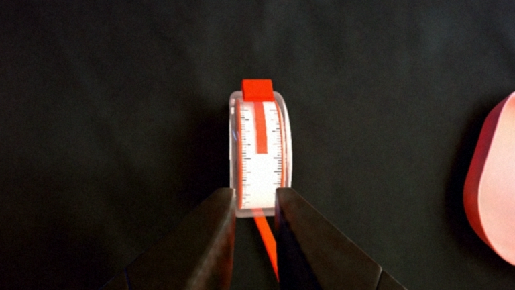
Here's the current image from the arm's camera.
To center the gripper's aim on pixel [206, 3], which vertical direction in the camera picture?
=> up
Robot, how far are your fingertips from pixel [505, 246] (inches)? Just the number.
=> 9.4
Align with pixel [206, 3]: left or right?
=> left
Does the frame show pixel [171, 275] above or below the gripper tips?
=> below
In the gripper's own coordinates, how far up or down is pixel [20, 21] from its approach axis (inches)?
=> up by 1.9
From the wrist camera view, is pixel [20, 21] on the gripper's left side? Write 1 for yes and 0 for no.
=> 1
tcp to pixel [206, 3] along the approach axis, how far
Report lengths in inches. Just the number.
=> 5.0
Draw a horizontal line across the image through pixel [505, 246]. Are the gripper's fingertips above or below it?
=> above
